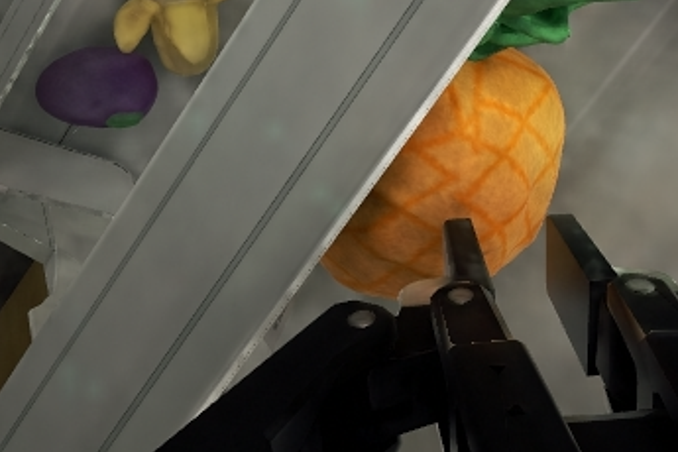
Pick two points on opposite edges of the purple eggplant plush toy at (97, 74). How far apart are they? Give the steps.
True size ≈ 6.1 cm
Edges: (97, 45), (97, 127)
Size in pixels = 127 - 45 = 82 px
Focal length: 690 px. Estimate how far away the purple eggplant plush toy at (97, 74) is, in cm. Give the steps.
Depth = focal length × true size / size in pixels = 690 × 6.1 / 82 = 51.3 cm
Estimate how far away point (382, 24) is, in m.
0.174
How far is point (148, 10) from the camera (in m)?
0.501
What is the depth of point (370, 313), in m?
0.120
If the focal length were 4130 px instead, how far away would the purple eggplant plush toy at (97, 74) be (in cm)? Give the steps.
Depth = focal length × true size / size in pixels = 4130 × 6.1 / 82 = 307.2 cm
